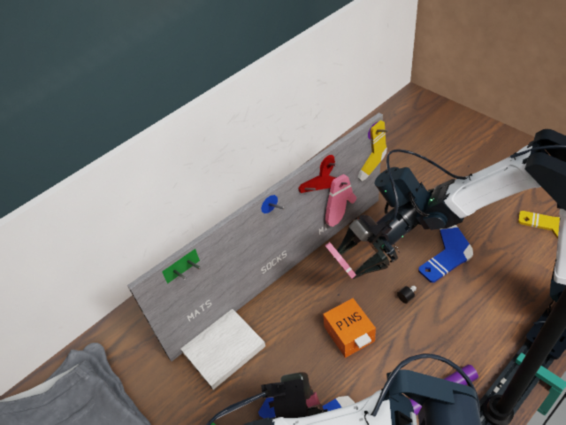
In this image, the depth of the rack @ (187, 302) is roughly 1079 millimeters.
Ranking the yellow sock cutout @ (531, 218) and pixel (13, 413) by depth, the farther comes out as the yellow sock cutout @ (531, 218).
The case @ (338, 322) appears at a camera distance of 1115 millimeters.
From the lens, the red hanger @ (317, 183) is about 1154 millimeters away.
The estimated depth of the blue sock cutout @ (451, 252) from the camera is 1264 millimeters.
Comparing how far pixel (22, 269) and the pink mitten cutout @ (336, 191) are from the camera, the farther is the pink mitten cutout @ (336, 191).
As far as I can tell, pixel (218, 139) is 1231 millimeters from the camera.
